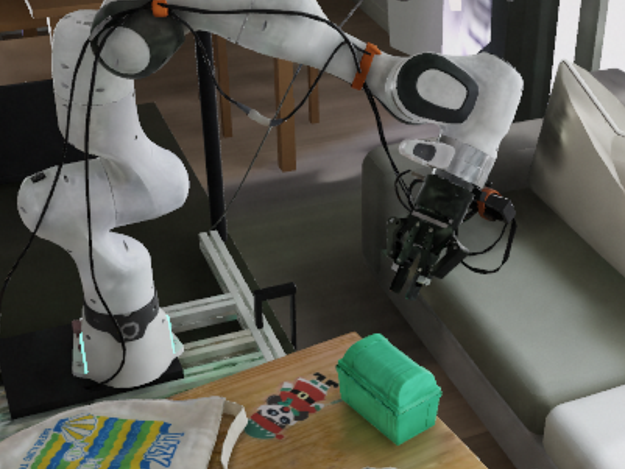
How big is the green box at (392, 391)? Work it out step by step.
True size ≈ 15.9 cm
Endpoints: (346, 352), (433, 425)
Size in pixels = √((433 - 346)² + (425 - 352)²) = 114 px
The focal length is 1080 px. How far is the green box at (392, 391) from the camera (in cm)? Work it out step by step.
Depth = focal length × true size / size in pixels = 1080 × 15.9 / 114 = 150.6 cm
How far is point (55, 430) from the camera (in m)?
1.472
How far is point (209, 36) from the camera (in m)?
2.029
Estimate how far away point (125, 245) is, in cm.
173.2
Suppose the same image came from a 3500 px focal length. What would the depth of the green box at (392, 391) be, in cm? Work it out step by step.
Depth = focal length × true size / size in pixels = 3500 × 15.9 / 114 = 488.2 cm
